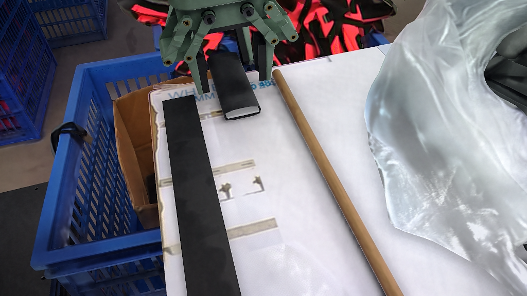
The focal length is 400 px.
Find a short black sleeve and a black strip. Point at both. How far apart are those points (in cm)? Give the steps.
Short black sleeve: pixel (226, 63), depth ≈ 48.2 cm
Black strip: pixel (208, 223), depth ≈ 32.7 cm
Offset across the image ≈ 16.3 cm
Depth offset = 48.2 - 32.7 = 15.5 cm
Distance = √(offset across the image² + depth offset²) = √(16.3² + 15.5²) = 22.5 cm
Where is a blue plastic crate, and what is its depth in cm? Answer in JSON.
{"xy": [68, 154], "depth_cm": 82.0}
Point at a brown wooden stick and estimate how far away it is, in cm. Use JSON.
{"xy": [286, 93], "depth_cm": 43.8}
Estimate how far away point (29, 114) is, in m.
1.615
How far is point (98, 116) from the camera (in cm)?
108.7
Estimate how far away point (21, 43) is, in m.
1.693
